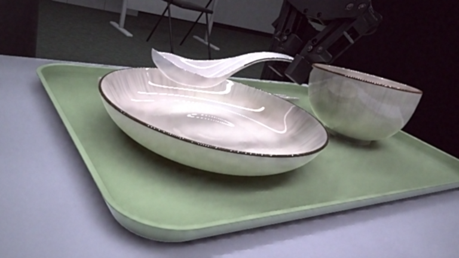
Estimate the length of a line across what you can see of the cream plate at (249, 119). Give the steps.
True size ≈ 16.3 cm
Edges: (104, 106), (328, 143)
Size in the image = √((328 − 104)² + (143 − 106)²) = 227 px
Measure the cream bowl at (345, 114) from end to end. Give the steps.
True size ≈ 9.9 cm
Edges: (308, 95), (408, 120)
Size in the image = √((408 − 308)² + (120 − 95)²) = 103 px
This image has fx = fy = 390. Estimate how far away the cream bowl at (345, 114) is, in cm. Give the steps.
Distance = focal length × true size / size in the image = 390 × 9.9 / 103 = 37.5 cm
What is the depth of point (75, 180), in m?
0.224
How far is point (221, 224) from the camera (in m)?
0.194
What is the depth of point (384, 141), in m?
0.445
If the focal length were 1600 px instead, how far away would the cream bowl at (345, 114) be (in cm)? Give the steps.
Distance = focal length × true size / size in the image = 1600 × 9.9 / 103 = 153.8 cm
